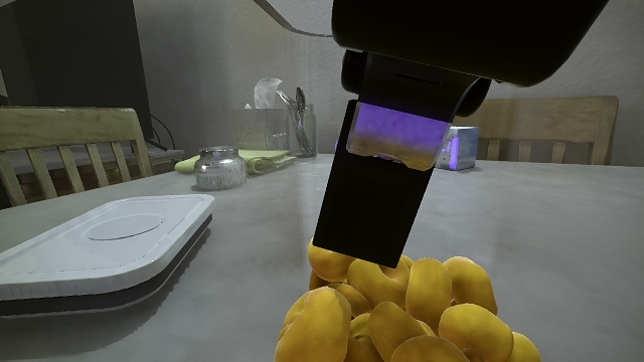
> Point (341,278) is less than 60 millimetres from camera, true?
Nope
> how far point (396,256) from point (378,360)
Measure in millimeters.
45 millimetres
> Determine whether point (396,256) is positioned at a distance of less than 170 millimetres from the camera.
Yep
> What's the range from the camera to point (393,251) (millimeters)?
68 millimetres
